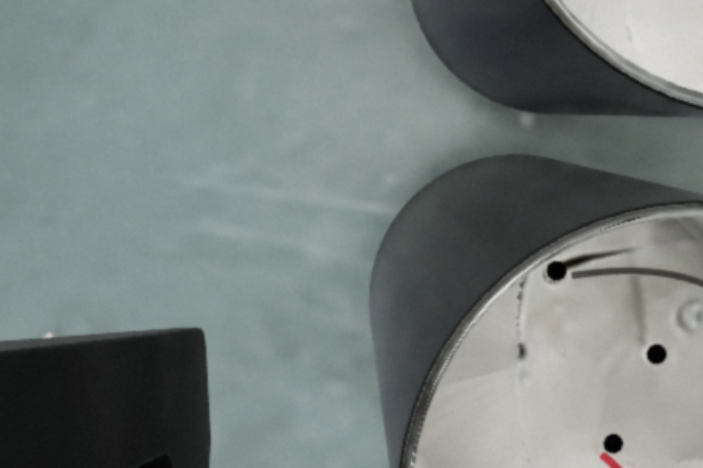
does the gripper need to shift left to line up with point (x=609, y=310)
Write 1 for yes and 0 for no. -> 0
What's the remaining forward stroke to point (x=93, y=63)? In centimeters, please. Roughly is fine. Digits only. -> 21
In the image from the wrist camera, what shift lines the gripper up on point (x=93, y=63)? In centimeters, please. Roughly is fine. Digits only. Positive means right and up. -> -11, 1
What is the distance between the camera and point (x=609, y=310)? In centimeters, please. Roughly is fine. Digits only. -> 24
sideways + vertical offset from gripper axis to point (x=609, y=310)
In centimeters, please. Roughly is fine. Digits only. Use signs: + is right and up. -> 4, -5
